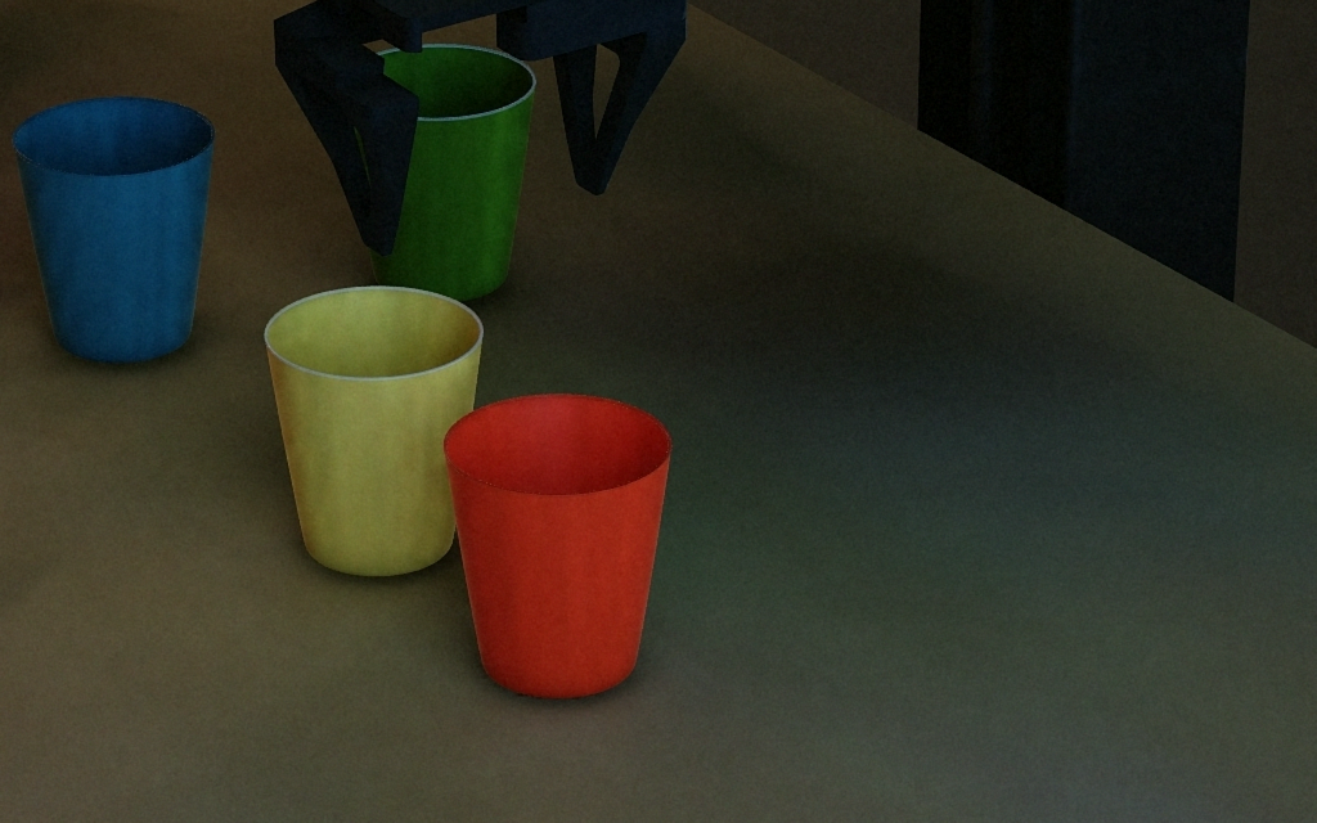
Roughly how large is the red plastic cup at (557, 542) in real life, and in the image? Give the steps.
Real span ≈ 10.8 cm
Opposite edges: (557, 393), (557, 698)
Apparent span = 698 − 393 = 305 px
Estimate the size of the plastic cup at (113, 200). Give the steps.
Real span ≈ 10.7 cm
Opposite edges: (113, 96), (113, 362)
Apparent span = 362 − 96 = 266 px
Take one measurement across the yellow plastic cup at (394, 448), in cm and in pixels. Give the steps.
Real span ≈ 10.6 cm
Opposite edges: (365, 286), (417, 570)
Apparent span = √((417 − 365)² + (570 − 286)²) = 289 px
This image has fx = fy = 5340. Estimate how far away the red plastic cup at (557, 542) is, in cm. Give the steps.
Depth = focal length × real span / apparent span = 5340 × 10.8 / 305 = 189.1 cm
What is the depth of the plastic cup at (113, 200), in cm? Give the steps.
Depth = focal length × real span / apparent span = 5340 × 10.7 / 266 = 214.8 cm
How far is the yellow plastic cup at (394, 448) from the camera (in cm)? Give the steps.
Depth = focal length × real span / apparent span = 5340 × 10.6 / 289 = 195.9 cm
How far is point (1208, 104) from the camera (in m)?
2.34
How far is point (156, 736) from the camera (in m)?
1.81
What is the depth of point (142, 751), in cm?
180.1
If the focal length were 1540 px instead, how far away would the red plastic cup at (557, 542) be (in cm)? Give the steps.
Depth = focal length × real span / apparent span = 1540 × 10.8 / 305 = 54.5 cm
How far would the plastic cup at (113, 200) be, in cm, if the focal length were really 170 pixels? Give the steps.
Depth = focal length × real span / apparent span = 170 × 10.7 / 266 = 6.8 cm
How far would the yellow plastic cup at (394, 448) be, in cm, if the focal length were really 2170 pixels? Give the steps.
Depth = focal length × real span / apparent span = 2170 × 10.6 / 289 = 79.6 cm
